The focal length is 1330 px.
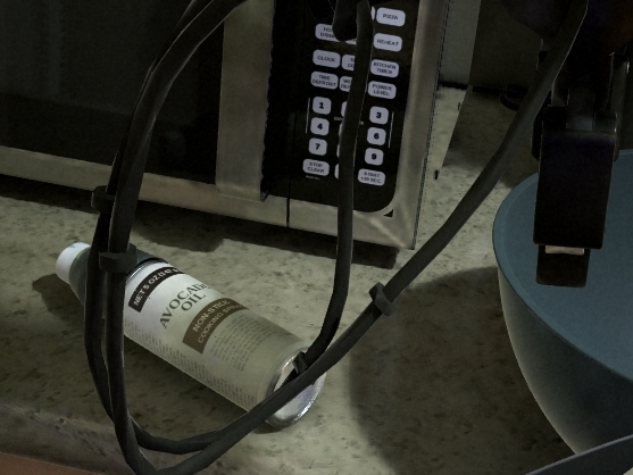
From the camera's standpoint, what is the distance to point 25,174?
948 millimetres

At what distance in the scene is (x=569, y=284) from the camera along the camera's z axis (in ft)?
1.850

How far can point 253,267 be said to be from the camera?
3.008 feet

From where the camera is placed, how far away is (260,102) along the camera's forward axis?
83.4 cm

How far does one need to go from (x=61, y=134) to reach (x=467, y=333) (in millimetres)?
310

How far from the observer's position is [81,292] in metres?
0.817

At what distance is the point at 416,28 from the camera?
83.0cm

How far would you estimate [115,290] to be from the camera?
0.361 metres

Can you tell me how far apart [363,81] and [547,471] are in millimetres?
312

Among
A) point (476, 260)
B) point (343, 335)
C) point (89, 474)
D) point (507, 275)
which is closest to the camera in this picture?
point (343, 335)

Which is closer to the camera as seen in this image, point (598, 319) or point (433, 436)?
point (433, 436)

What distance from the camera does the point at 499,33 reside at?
4.018 feet

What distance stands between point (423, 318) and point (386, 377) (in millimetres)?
77

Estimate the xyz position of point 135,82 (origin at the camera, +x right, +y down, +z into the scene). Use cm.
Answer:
(-12.1, -10.4, 89.0)

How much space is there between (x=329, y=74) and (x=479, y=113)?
0.365 meters

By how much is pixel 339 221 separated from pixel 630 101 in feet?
1.831

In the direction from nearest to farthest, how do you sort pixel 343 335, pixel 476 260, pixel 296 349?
pixel 343 335, pixel 296 349, pixel 476 260

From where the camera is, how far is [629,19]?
486 millimetres

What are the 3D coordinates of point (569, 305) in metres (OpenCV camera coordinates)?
(0.154, 0.041, 0.810)

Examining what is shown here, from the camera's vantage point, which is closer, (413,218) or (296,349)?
(296,349)

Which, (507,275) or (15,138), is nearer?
(507,275)

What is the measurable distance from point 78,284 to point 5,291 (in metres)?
0.072

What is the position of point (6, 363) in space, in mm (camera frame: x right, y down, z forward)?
(-184, 75, 792)
